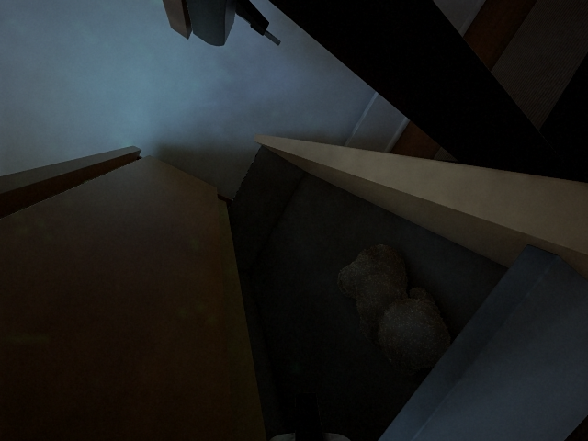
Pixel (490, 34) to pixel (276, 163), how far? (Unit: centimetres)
78.9 cm.
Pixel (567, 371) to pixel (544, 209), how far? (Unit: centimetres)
12.7 cm.
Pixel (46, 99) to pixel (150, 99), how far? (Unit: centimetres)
25.0 cm.
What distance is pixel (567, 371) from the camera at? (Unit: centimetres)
15.1 cm.
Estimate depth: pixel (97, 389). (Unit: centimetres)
14.1 cm.
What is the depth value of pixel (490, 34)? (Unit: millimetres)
795 mm.
